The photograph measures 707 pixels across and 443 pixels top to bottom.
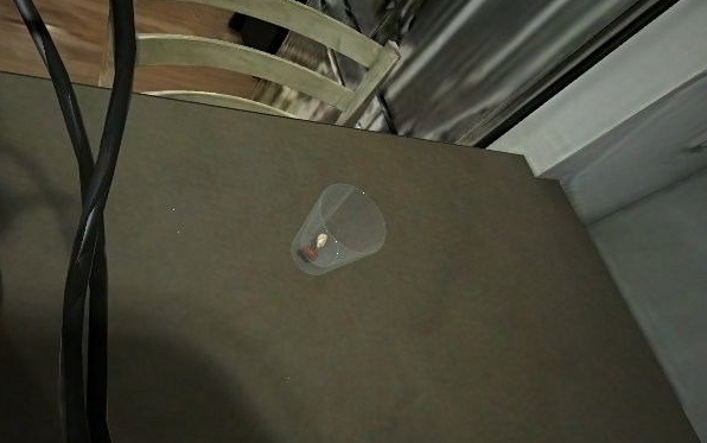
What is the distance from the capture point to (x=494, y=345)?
563mm

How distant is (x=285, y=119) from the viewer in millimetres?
542

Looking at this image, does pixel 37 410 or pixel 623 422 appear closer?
pixel 37 410

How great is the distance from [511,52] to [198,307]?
767 millimetres

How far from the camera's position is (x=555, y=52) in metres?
0.785

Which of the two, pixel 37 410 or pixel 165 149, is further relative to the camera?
pixel 165 149

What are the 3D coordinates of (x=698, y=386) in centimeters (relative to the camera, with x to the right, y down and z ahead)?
(99.7, 47.7, 126.3)

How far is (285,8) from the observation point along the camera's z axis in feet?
2.257

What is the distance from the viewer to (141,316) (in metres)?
0.339

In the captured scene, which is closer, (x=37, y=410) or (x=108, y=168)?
(x=108, y=168)

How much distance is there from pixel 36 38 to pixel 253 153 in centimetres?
36.2

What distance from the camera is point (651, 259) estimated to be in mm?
1351

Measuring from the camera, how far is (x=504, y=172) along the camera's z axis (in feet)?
2.661

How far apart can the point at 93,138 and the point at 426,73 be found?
799 mm

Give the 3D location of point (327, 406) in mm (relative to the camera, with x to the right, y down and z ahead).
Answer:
(-24, 169, 392)

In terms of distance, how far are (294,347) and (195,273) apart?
113 mm

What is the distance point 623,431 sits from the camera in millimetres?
633
